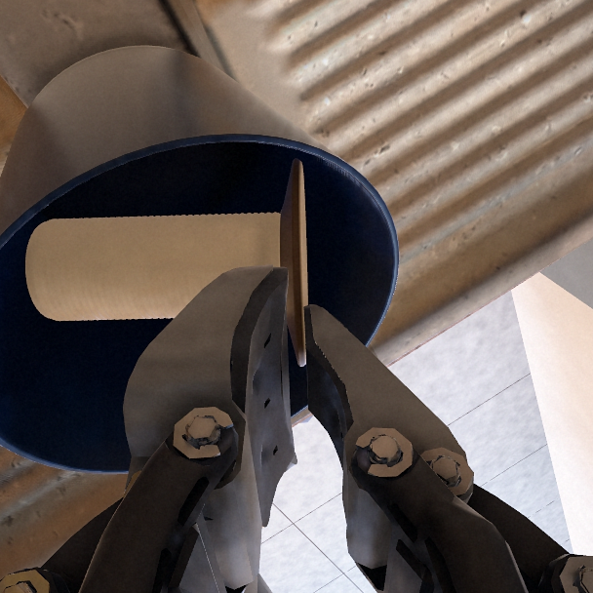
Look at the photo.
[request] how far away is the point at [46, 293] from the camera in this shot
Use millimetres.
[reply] Approximately 138 mm.
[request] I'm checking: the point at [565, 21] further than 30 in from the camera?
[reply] No
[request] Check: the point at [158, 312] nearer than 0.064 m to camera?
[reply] No
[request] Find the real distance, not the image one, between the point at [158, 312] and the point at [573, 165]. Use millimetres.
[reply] That's roughly 342 mm.
